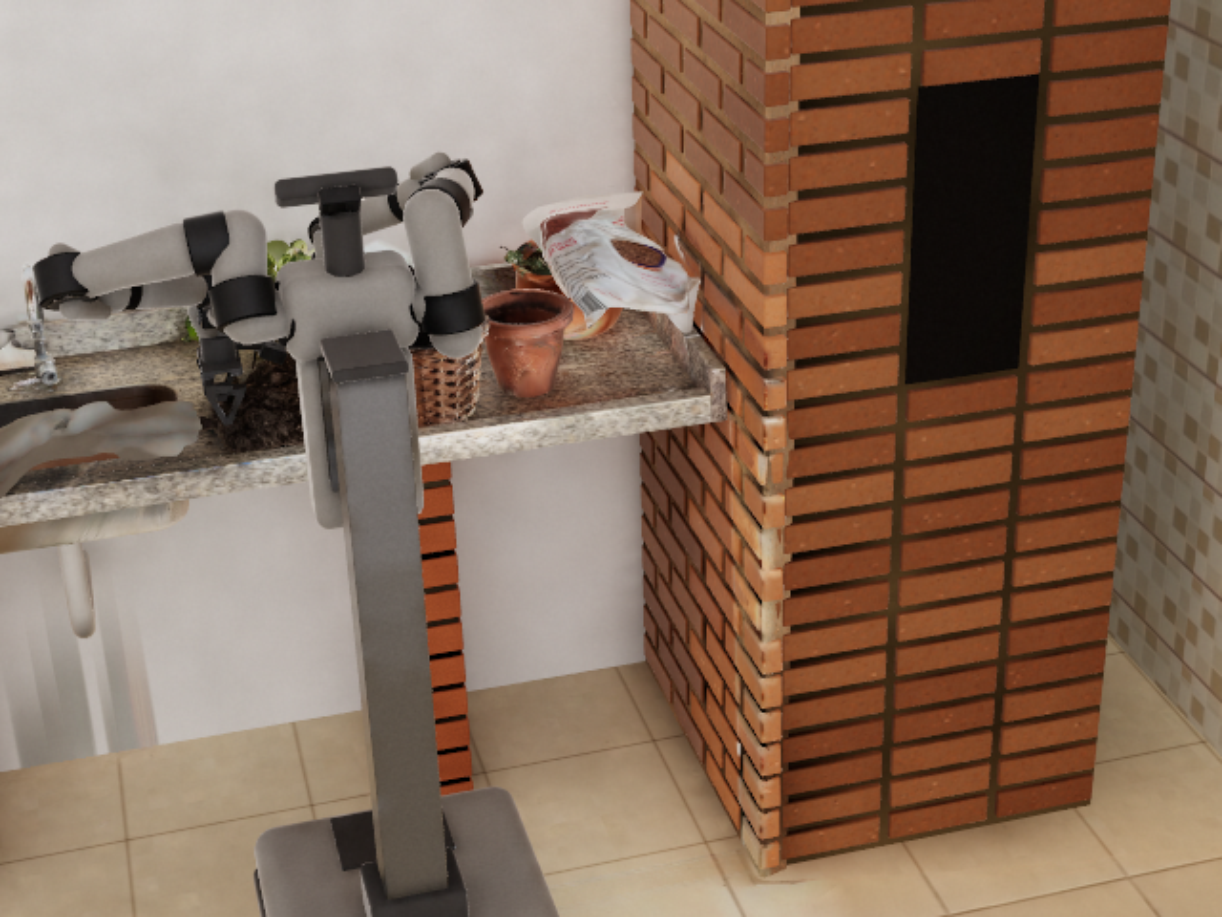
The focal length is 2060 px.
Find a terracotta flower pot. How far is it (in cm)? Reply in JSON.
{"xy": [545, 321], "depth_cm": 350.6}
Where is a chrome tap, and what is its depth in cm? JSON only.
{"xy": [39, 337], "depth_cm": 365.3}
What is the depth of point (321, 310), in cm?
302.3
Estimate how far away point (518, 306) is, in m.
3.64
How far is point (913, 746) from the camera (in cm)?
378.2
